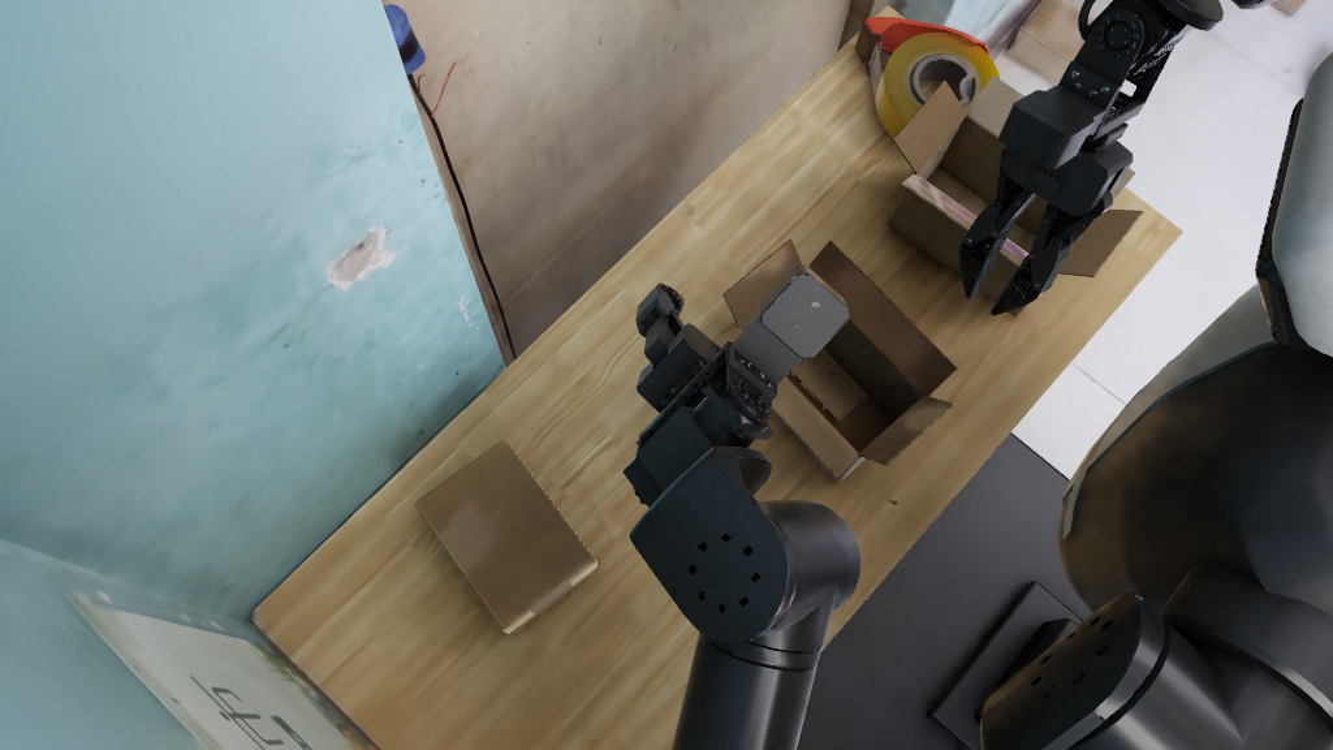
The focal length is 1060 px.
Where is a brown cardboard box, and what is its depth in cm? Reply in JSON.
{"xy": [518, 531], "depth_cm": 100.0}
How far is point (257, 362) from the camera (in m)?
0.737
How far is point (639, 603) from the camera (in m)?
1.071
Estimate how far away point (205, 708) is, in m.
0.695
